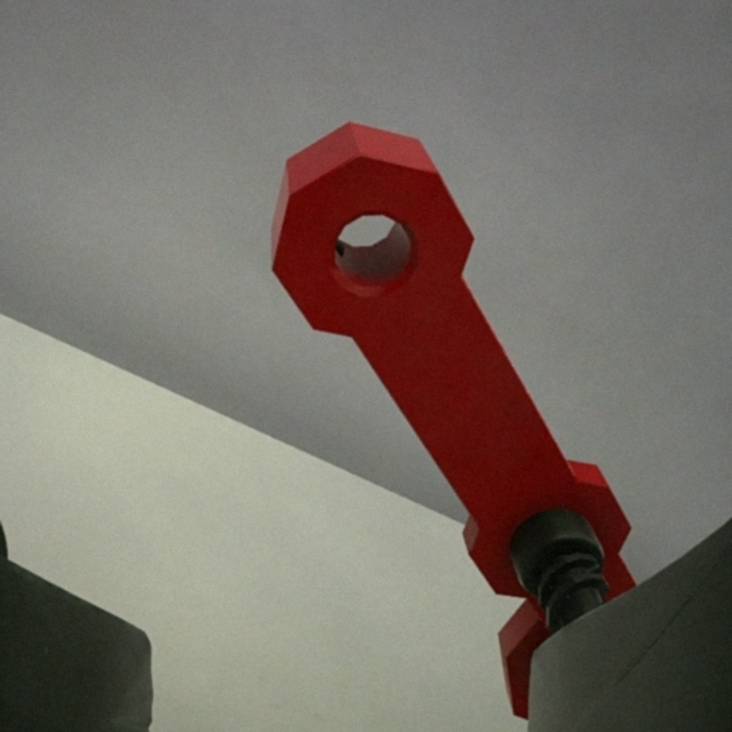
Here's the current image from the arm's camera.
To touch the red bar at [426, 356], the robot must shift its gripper one centimetre right, two centimetres up and five centimetres forward.
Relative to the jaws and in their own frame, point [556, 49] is eleven centimetres right, nine centimetres up and forty-two centimetres forward.
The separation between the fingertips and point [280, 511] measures thirty-nine centimetres.
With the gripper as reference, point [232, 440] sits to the left.
